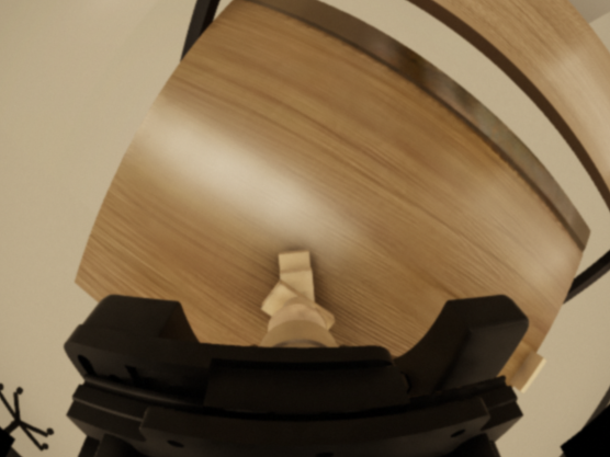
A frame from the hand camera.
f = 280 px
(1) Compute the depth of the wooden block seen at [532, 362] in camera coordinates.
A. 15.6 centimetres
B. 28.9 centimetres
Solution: B.
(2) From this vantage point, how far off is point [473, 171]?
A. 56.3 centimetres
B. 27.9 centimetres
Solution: B.
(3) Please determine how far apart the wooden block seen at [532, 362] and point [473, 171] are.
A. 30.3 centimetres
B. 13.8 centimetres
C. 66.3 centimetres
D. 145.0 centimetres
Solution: A.
